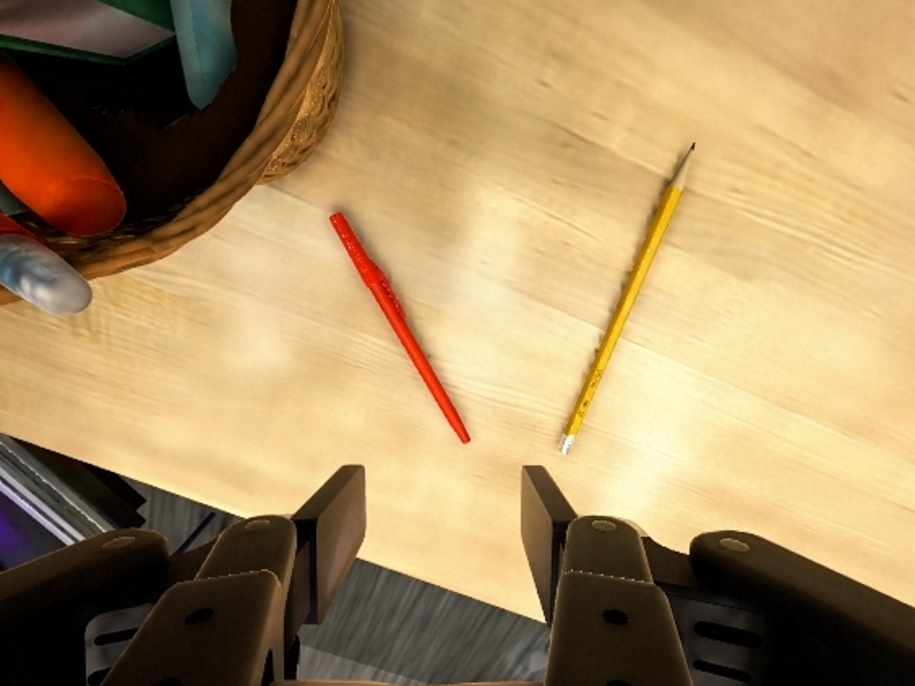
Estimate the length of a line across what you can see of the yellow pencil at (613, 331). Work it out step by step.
Actual size ~ 17.5 cm
Edge pixels: (562, 452), (694, 142)
Apparent size = sqrt((694 - 562)**2 + (452 - 142)**2) = 337 px
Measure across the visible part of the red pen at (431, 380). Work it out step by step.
Actual size ~ 11.1 cm
Edge pixels: (375, 283), (467, 442)
Apparent size = sqrt((467 - 375)**2 + (442 - 283)**2) = 184 px
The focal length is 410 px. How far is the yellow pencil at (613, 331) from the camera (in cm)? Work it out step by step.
Distance = focal length * actual size / apparent size = 410 * 17.5 / 337 = 21.3 cm
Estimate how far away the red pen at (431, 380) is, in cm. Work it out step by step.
Distance = focal length * actual size / apparent size = 410 * 11.1 / 184 = 24.7 cm
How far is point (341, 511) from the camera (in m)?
0.092
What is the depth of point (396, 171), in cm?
20.7
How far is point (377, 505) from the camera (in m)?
0.296
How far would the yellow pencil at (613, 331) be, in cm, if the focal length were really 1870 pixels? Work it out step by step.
Distance = focal length * actual size / apparent size = 1870 * 17.5 / 337 = 97.1 cm
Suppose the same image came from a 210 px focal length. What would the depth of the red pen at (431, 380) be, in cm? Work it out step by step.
Distance = focal length * actual size / apparent size = 210 * 11.1 / 184 = 12.7 cm
